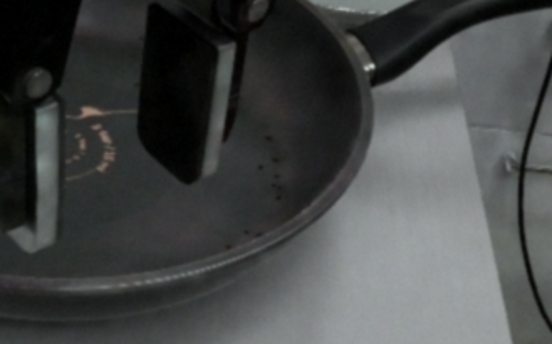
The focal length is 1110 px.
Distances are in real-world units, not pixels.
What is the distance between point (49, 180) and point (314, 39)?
42.8cm

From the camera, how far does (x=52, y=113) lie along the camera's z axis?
0.197 meters

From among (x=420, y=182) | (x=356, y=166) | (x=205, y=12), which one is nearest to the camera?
(x=205, y=12)

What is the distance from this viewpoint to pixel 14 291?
431 millimetres

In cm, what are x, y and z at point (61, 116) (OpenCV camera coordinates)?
(-3.9, -1.0, 19.9)

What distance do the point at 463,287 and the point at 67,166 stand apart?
20.9cm

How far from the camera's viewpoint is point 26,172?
20.6 centimetres

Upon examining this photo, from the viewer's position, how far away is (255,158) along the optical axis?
0.600 meters

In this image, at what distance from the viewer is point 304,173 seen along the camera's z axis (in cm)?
58.3

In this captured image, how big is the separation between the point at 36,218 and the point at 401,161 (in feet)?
1.412

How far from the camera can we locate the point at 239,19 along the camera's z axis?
0.217 m

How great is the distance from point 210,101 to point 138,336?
28.7cm

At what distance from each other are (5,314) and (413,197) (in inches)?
9.34

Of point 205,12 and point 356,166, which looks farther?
point 356,166

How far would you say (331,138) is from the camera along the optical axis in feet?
1.921

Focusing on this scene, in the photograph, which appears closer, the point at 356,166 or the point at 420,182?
the point at 356,166

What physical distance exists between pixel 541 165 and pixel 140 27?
2.859 ft

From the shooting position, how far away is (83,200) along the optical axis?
1.813 ft

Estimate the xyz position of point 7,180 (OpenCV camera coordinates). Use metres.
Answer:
(-0.050, 0.002, 0.204)

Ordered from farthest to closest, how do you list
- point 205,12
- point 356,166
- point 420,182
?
point 420,182
point 356,166
point 205,12

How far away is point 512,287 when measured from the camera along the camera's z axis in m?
1.574

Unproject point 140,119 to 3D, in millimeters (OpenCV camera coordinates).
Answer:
(-30, -12, 248)
